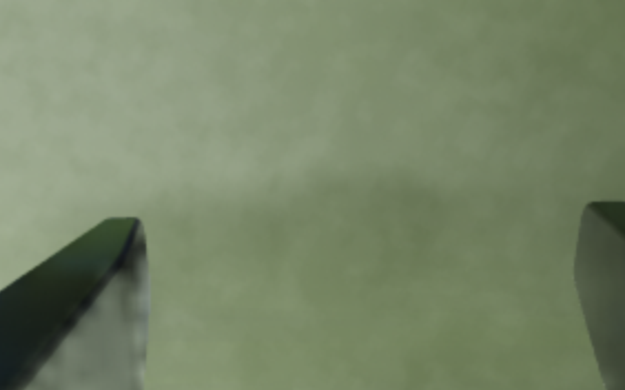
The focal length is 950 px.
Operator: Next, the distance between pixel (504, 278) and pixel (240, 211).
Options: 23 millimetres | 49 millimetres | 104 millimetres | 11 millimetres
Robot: 49 millimetres
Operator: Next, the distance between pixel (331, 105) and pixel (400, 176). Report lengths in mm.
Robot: 17 millimetres.
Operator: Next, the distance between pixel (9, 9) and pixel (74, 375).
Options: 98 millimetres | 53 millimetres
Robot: 98 millimetres
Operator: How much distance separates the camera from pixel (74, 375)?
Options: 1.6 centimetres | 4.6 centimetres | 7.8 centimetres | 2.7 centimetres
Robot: 7.8 centimetres
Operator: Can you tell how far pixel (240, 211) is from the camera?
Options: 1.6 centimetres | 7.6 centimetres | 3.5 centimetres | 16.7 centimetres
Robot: 16.7 centimetres
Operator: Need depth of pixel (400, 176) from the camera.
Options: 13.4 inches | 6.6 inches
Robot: 6.6 inches
